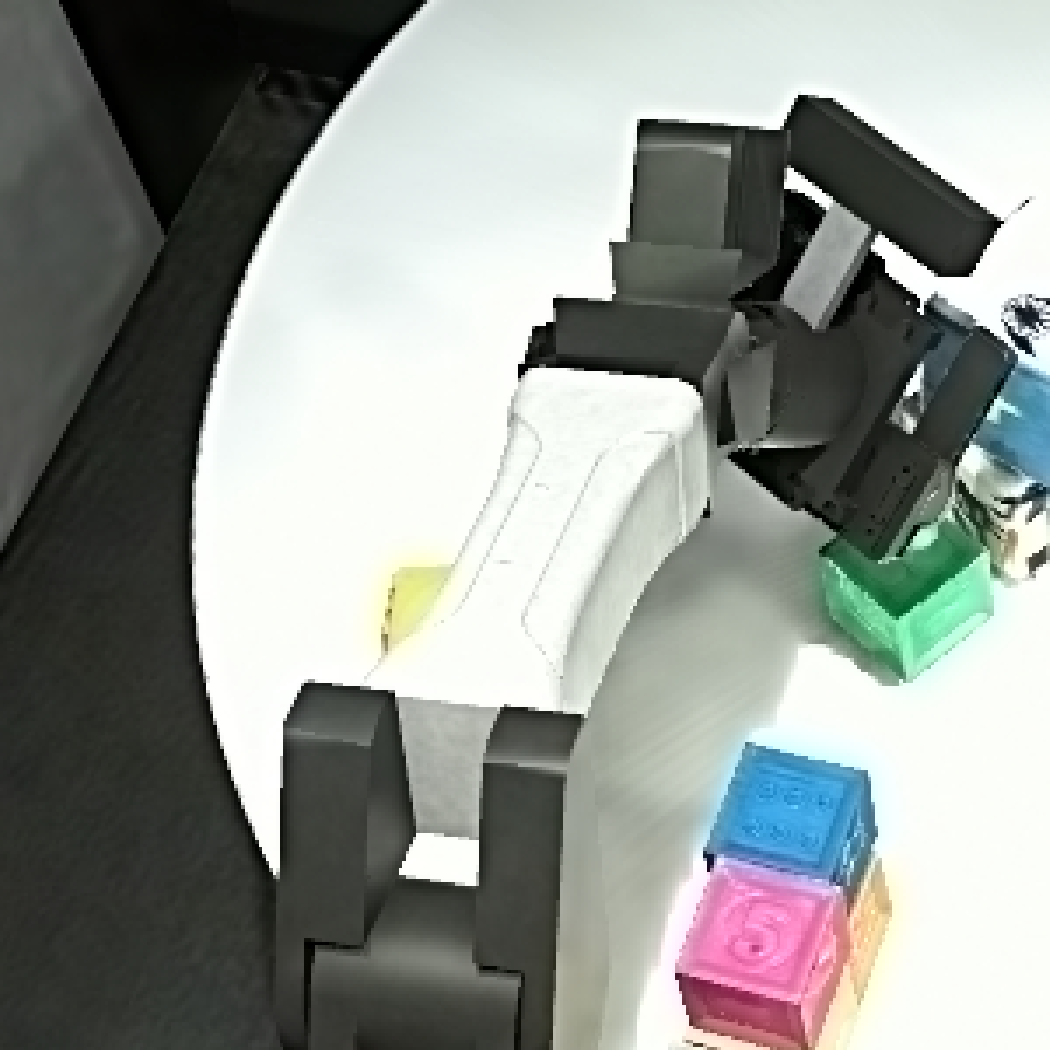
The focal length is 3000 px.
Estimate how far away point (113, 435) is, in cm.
246.7
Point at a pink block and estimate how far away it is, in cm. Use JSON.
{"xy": [750, 922], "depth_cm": 120.5}
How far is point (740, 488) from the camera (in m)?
1.441
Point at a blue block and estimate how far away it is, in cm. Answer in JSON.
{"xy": [817, 803], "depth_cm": 122.7}
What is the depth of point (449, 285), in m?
1.536
